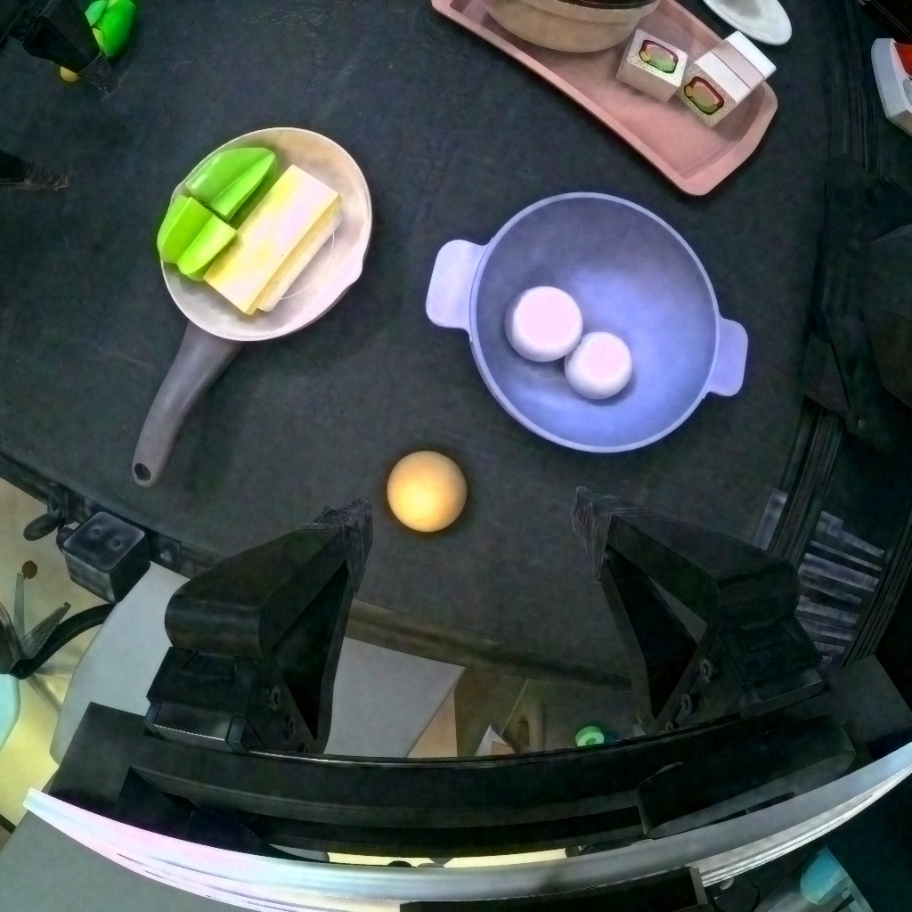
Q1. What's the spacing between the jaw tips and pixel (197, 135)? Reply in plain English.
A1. The gap is 11.2 inches.

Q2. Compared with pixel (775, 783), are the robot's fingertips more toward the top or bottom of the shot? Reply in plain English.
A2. The robot's fingertips are closer to the top edge than pixel (775, 783).

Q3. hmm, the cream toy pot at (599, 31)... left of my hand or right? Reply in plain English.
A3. Right, no doubt.

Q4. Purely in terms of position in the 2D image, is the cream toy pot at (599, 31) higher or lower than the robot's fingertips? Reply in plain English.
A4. In the 2D image, the cream toy pot at (599, 31) appears higher than the robot's fingertips.

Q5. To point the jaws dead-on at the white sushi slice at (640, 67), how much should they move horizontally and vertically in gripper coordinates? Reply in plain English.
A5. The alignment correction needed for the white sushi slice at (640, 67) in gripper coordinates is 4.3 inches to the right and 7.6 inches up.

